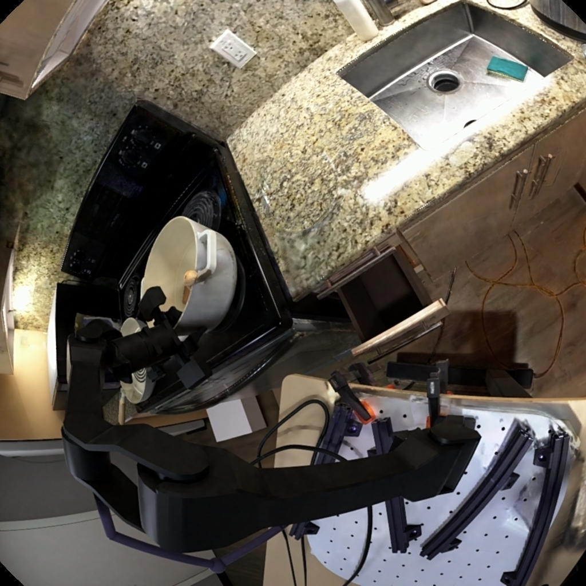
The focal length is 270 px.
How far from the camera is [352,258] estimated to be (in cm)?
49.8

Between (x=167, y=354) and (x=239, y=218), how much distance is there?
34.6cm

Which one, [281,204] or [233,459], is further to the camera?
[281,204]

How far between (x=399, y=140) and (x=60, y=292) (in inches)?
53.50

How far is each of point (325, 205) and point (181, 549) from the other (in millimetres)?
569

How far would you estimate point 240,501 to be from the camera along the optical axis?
13.2cm

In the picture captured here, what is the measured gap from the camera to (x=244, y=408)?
155.2cm

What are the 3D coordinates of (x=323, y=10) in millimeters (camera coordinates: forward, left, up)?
(465, -85, 781)

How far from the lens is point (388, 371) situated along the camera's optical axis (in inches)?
44.99

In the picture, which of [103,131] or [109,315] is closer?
[103,131]

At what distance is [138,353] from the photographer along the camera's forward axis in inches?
13.58

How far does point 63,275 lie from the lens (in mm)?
949

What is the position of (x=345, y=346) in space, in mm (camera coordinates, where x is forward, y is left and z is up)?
(957, -188, -192)

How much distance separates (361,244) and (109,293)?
1209 millimetres

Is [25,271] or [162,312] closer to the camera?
[162,312]

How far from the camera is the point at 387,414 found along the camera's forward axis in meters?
0.388

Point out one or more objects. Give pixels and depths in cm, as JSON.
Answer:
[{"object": "cream pan", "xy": [131, 392], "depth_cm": 80.9}, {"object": "drawer", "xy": [371, 303], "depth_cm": 85.3}, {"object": "white soap bottle", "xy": [353, 7], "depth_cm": 40.9}, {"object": "sink cabinet door", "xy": [435, 234], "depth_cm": 61.9}]

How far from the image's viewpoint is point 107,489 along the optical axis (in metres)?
0.137
